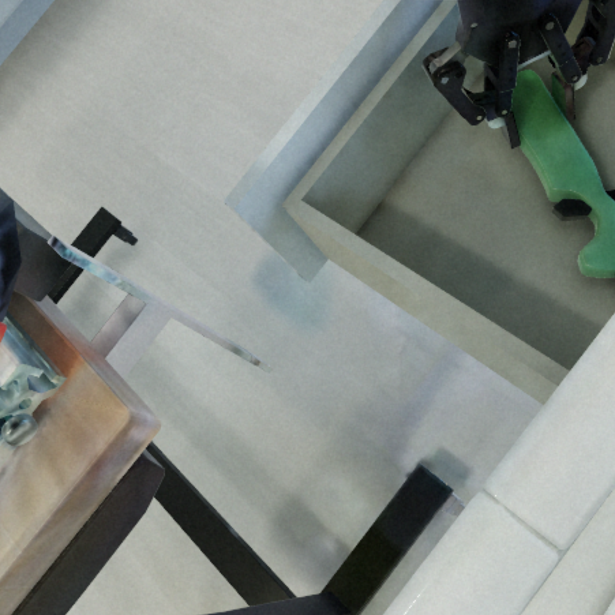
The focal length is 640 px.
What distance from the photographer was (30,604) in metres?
0.342

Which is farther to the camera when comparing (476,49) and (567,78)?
(567,78)

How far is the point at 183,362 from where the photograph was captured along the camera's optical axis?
4.793 feet

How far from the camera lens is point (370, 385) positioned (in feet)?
4.185

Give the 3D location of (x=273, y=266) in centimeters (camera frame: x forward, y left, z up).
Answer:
(145.6, 7.7, 9.3)

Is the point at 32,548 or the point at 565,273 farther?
the point at 565,273

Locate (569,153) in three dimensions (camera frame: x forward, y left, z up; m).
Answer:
(0.473, -0.195, 0.115)

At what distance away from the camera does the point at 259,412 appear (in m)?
1.347

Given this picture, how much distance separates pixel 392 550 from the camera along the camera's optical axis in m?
1.049

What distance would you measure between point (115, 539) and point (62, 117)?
1.800m

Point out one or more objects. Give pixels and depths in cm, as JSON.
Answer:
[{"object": "green utility lighter", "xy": [539, 108], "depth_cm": 49.5}]

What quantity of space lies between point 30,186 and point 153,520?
1.056m

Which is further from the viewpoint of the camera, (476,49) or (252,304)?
(252,304)

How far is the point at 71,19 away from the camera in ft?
6.742

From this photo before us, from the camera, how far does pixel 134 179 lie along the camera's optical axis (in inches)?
67.45

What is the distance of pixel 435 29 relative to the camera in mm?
474

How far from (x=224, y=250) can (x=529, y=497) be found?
4.295 feet

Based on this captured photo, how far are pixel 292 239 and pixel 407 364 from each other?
78.8cm
